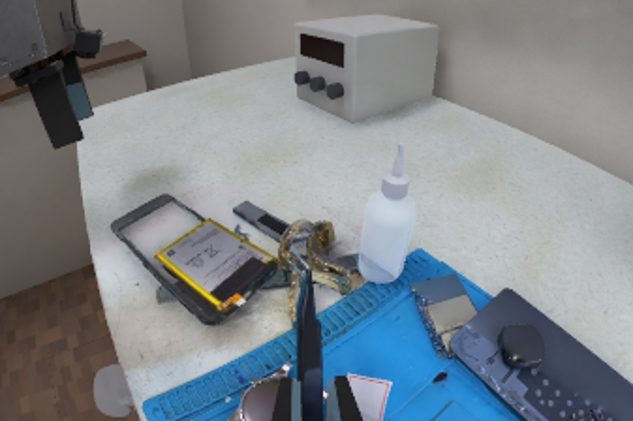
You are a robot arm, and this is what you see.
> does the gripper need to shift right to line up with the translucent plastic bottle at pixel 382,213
Yep
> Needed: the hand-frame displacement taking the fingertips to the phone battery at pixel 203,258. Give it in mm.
Left by 78 mm / up by 16 mm / forward by 152 mm
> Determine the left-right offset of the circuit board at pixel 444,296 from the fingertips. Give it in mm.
Right by 102 mm
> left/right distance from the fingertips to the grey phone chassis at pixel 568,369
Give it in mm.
Right by 172 mm
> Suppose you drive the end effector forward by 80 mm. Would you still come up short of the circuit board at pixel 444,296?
Yep
